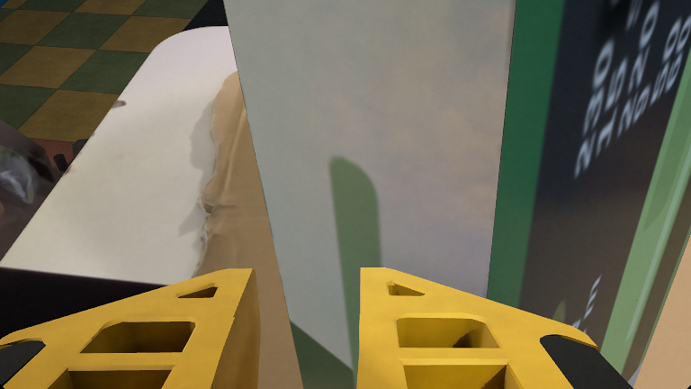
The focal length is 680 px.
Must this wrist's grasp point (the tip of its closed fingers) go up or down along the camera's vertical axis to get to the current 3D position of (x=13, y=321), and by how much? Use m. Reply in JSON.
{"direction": "down", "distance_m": 0.072}

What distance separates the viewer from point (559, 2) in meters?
0.085

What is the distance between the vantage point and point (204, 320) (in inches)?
3.13

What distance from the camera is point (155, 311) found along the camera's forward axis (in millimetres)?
82

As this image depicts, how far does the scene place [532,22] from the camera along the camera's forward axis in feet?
0.269

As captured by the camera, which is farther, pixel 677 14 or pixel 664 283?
pixel 664 283

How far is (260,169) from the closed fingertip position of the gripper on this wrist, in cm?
4.9

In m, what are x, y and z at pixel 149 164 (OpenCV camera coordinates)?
(-0.169, -0.026, 0.586)

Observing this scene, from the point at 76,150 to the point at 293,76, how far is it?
75.43 inches

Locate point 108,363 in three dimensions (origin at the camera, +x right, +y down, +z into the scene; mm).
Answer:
(-24, 17, 69)

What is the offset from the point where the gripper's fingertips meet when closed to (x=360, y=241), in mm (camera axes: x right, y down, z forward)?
(9, -5, 28)

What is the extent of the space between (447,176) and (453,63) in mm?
20

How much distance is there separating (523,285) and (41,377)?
8.5cm

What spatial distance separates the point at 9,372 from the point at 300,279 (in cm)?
9.9

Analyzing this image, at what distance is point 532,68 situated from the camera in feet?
0.287

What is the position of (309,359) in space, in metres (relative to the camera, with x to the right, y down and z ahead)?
(-0.010, 0.046, 0.188)

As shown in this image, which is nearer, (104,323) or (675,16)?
(104,323)

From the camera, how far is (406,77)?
3.84 inches

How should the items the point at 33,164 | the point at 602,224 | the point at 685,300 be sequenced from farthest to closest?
the point at 33,164
the point at 685,300
the point at 602,224

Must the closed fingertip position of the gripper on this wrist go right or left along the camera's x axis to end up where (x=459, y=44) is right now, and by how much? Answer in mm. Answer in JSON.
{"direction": "right", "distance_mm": 20}

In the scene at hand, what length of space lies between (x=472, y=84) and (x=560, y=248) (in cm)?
5.3

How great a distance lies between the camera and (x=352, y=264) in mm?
140

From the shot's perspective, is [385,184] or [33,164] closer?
[385,184]

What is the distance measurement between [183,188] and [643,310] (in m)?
0.407

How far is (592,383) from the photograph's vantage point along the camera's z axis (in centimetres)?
6.4

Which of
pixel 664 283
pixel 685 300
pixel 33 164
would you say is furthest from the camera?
pixel 33 164

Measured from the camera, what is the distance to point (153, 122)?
63.3 centimetres
